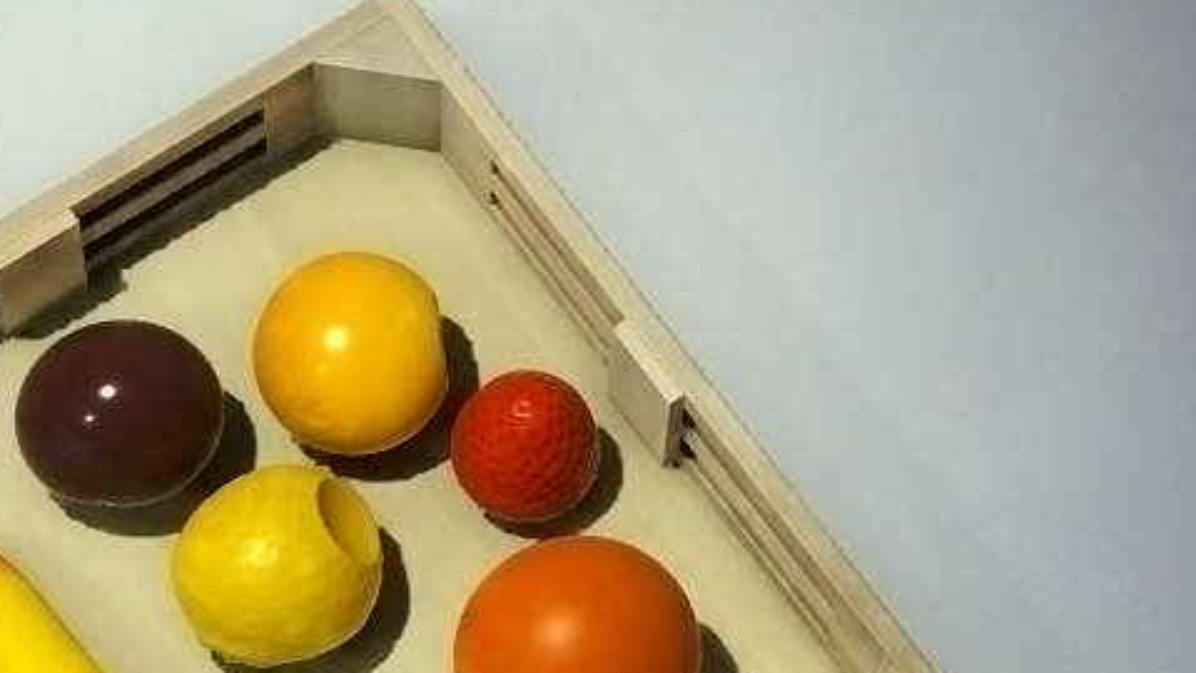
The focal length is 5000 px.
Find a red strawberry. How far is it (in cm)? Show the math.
Pixel: (507, 422)
Opposite edges: (473, 501), (580, 393)
Size in the image = √((580 − 473)² + (501 − 393)²) = 152 px
Real size ≈ 4.5 cm
Depth = focal length × real size / size in the image = 5000 × 4.5 / 152 = 148.0 cm
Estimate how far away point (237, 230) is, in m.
1.54
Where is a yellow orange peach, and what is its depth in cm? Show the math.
Pixel: (379, 390)
Opposite edges: (336, 254), (360, 453)
Size in the image = √((360 − 336)² + (453 − 254)²) = 200 px
Real size ≈ 6.0 cm
Depth = focal length × real size / size in the image = 5000 × 6.0 / 200 = 150.0 cm
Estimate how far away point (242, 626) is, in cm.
144.9
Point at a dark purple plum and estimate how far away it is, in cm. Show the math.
Pixel: (145, 439)
Opposite edges: (15, 412), (224, 412)
Size in the image = 224 − 15 = 209 px
Real size ≈ 6.2 cm
Depth = focal length × real size / size in the image = 5000 × 6.2 / 209 = 148.3 cm
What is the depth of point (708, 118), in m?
1.57
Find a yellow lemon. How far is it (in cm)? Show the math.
Pixel: (272, 582)
Opposite edges: (184, 613), (373, 519)
Size in the image = √((373 − 184)² + (613 − 519)²) = 211 px
Real size ≈ 6.3 cm
Depth = focal length × real size / size in the image = 5000 × 6.3 / 211 = 149.3 cm
